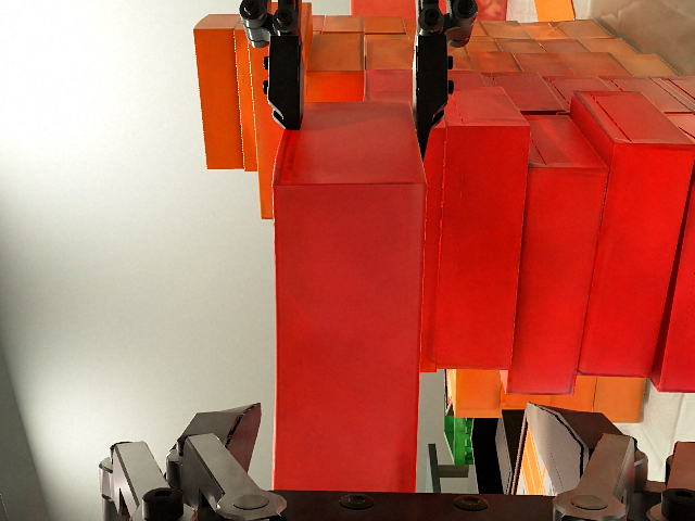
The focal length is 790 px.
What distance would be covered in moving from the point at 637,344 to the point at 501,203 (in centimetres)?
13.1

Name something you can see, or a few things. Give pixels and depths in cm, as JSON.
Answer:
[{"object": "red box", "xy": [369, 191], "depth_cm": 23.6}, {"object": "orange box", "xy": [218, 41], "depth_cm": 82.2}]

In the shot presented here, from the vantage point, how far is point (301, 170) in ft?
0.821

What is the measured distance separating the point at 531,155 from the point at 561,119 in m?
0.073

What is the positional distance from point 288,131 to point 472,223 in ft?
0.607

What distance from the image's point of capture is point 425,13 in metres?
0.290

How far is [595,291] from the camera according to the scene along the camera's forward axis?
465mm

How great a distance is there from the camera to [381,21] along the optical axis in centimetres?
89.2

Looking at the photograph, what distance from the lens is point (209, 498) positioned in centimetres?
13.6

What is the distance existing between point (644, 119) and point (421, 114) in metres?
0.226

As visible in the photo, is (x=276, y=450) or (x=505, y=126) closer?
(x=276, y=450)

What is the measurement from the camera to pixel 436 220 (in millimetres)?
447

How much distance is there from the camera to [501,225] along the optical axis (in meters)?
0.444

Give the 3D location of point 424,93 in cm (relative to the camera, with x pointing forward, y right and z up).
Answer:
(28.9, 2.8, 6.1)

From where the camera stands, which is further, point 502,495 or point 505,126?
point 505,126

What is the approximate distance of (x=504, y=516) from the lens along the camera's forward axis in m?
0.132

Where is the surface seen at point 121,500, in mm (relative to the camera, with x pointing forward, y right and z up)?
(144, -41, -44)

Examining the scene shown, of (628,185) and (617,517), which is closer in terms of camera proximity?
(617,517)
